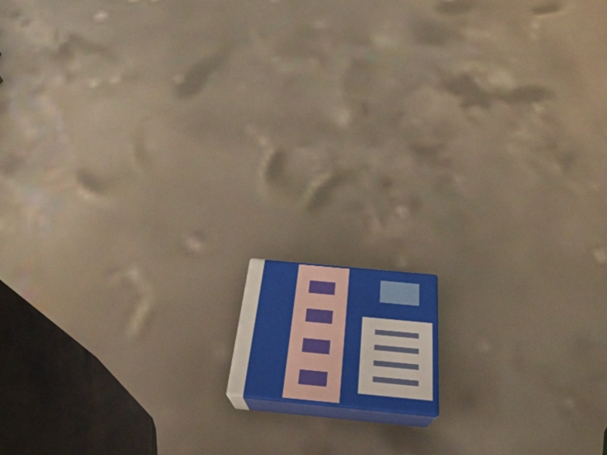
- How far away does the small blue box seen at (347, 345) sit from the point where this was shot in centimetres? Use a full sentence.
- The depth of the small blue box seen at (347, 345) is 15.2cm.
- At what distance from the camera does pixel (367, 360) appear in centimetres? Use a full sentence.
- Along the camera's viewing axis, pixel (367, 360) is 15.0cm out.
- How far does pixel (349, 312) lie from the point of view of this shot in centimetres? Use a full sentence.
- The distance from the camera to pixel (349, 312) comes out to 15.7cm.
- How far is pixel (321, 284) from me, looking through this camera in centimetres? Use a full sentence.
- The distance from the camera to pixel (321, 284) is 16.1cm.
